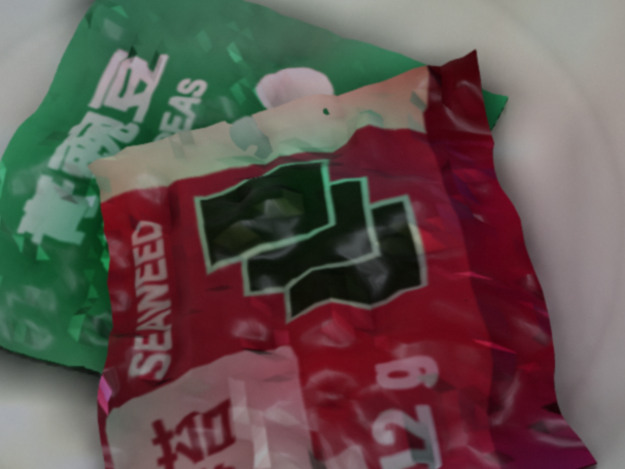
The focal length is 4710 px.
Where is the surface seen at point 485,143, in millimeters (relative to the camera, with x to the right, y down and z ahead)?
(36, -19, 977)

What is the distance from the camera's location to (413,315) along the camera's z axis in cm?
94.5

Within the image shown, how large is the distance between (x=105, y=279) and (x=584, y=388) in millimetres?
104

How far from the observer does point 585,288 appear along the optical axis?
968 millimetres

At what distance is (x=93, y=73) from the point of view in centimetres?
100.7

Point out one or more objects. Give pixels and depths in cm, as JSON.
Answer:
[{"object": "red snack packet", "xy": [240, 278], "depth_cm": 95.9}]

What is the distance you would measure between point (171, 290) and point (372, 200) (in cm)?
4.6

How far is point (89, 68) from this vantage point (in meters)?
1.009

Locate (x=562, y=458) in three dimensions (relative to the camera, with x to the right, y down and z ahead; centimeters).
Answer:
(5.0, 4.4, 93.3)

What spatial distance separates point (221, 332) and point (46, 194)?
63 millimetres

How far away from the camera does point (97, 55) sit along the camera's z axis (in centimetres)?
101.0

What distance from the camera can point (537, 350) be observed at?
3.102ft

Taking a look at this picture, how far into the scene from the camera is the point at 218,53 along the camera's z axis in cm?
100.2

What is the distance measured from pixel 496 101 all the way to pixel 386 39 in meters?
0.030

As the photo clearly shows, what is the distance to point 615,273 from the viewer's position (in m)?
0.968
